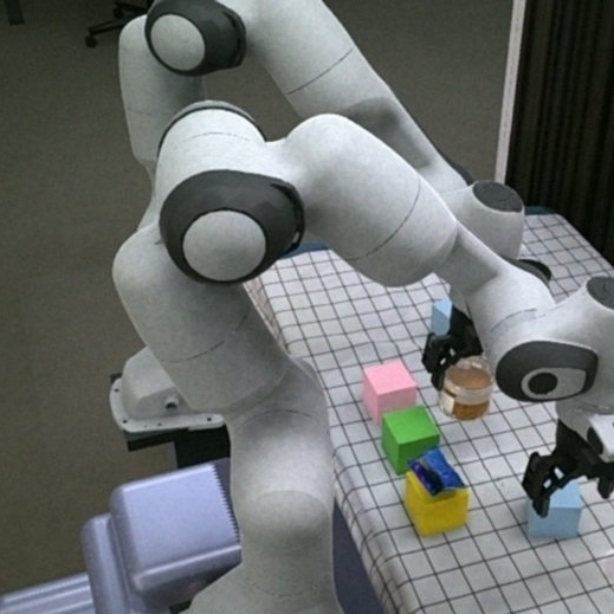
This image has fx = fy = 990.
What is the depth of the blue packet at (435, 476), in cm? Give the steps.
Real size ~ 5.1 cm
Edge pixels: (423, 485), (451, 465)
Size in pixels = sqrt((451 - 423)**2 + (485 - 465)**2) = 34 px
Depth = focal length * real size / size in pixels = 990 * 5.1 / 34 = 148.5 cm
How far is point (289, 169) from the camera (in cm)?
86.1
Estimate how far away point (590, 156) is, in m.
2.187
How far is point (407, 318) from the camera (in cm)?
186.8
